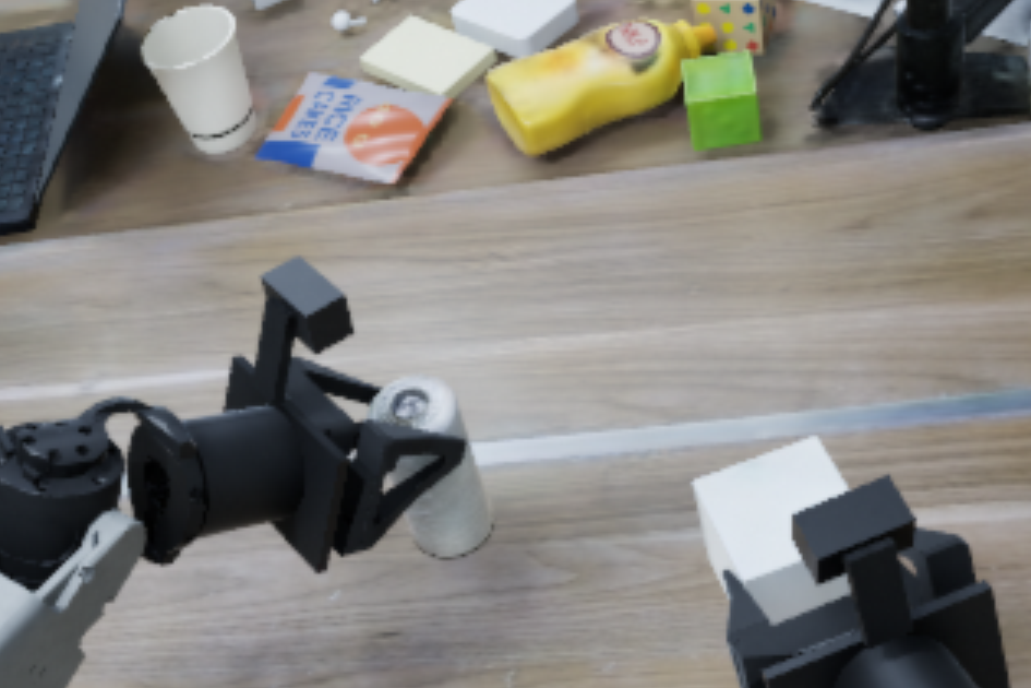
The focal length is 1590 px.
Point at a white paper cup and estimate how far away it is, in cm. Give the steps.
Pixel: (194, 86)
Edges: (181, 10), (212, 153)
Apparent span = sqrt((212 - 181)^2 + (153 - 10)^2) = 146 px
Real span ≈ 12.8 cm
Distance = focal length * real span / apparent span = 1590 * 12.8 / 146 = 139.4 cm
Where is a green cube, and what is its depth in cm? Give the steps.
Pixel: (718, 93)
Edges: (715, 56), (728, 147)
Apparent span = sqrt((728 - 715)^2 + (147 - 56)^2) = 92 px
Real span ≈ 7.3 cm
Distance = focal length * real span / apparent span = 1590 * 7.3 / 92 = 126.2 cm
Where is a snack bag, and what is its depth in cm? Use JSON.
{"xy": [361, 139], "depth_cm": 134.4}
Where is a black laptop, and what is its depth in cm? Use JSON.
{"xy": [34, 90], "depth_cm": 153.1}
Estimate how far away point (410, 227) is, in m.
1.22
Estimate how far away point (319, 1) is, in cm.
155.0
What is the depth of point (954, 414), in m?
0.98
